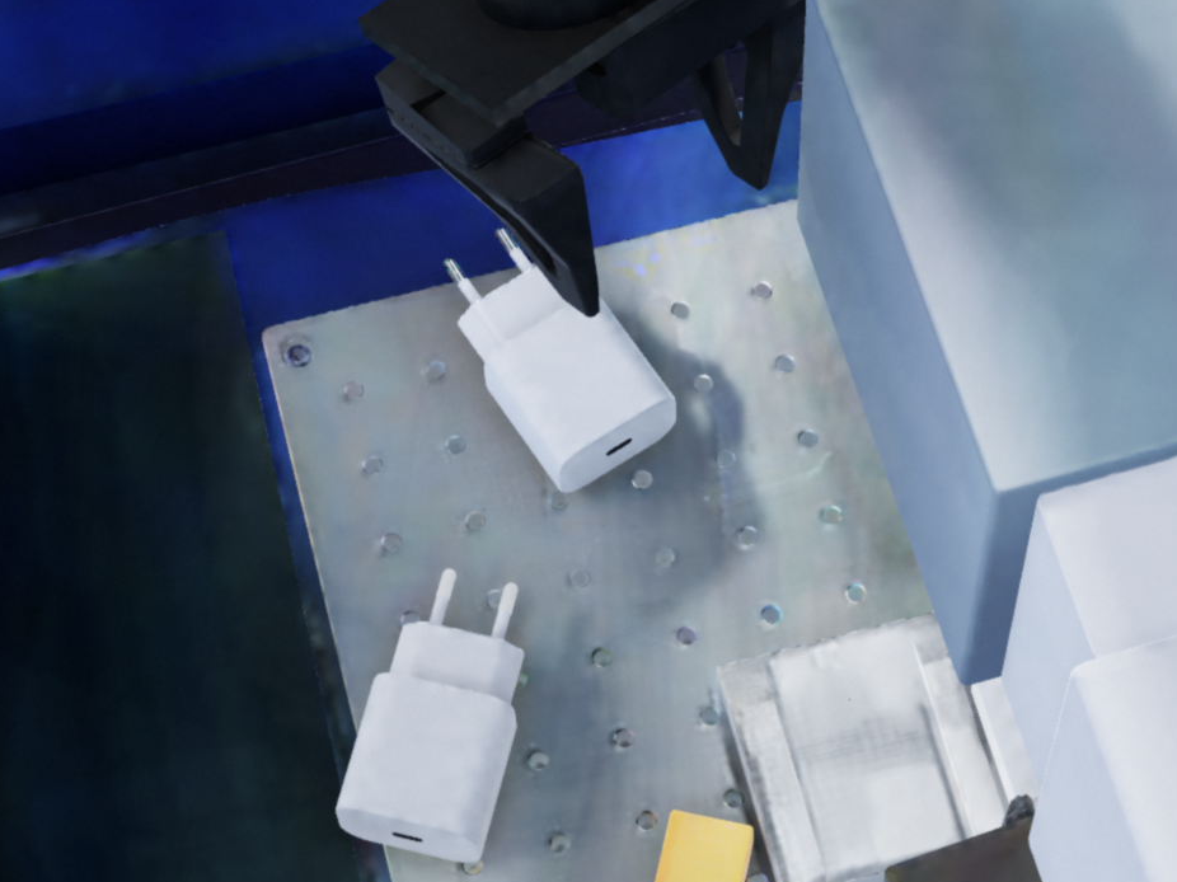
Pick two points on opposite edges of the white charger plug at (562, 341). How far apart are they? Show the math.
True span ≈ 4.2 cm
Edge pixels: (490, 393), (610, 308)
Span in the image = √((610 - 490)² + (393 - 308)²) = 147 px
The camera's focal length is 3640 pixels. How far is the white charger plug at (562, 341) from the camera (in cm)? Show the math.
Distance from the camera = focal length × true span / span in the image = 3640 × 4.2 / 147 = 104.0 cm
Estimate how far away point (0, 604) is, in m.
1.06
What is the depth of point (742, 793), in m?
1.02
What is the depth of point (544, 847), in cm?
101.3
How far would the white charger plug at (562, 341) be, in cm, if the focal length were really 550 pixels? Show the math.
Distance from the camera = focal length × true span / span in the image = 550 × 4.2 / 147 = 15.7 cm
